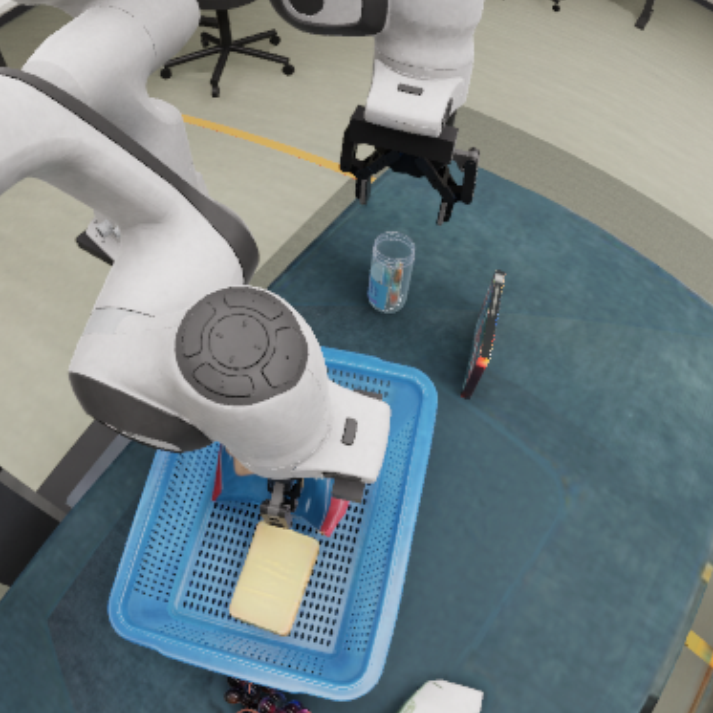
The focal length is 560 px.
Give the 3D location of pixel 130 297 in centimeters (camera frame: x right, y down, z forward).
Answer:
(-14.1, -4.2, 33.5)

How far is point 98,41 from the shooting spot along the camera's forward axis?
1.508 ft

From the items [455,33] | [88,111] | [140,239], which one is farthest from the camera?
[455,33]

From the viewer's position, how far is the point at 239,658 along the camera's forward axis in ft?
1.400

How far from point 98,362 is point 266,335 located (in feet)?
0.375

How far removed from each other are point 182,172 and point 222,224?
0.364 m

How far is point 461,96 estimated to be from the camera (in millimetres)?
473

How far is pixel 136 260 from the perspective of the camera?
347 mm

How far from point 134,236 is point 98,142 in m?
0.092

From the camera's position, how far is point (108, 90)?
488 millimetres

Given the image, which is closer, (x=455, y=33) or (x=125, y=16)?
(x=455, y=33)

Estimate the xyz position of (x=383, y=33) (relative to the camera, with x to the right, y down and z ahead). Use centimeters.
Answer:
(3.2, -27.6, 42.3)

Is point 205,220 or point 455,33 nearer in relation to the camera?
point 205,220

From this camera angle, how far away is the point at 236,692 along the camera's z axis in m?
0.479

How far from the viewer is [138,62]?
0.508 meters

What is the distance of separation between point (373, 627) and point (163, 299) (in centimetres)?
33.4

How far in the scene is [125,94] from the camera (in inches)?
20.20

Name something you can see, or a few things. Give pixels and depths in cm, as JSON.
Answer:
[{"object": "blue basket", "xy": [134, 624], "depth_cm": 44.0}, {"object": "yellow sponge", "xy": [285, 576], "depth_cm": 53.9}, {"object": "clear jar", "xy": [381, 281], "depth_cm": 71.0}, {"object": "thin flat box", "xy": [482, 345], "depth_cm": 63.1}]
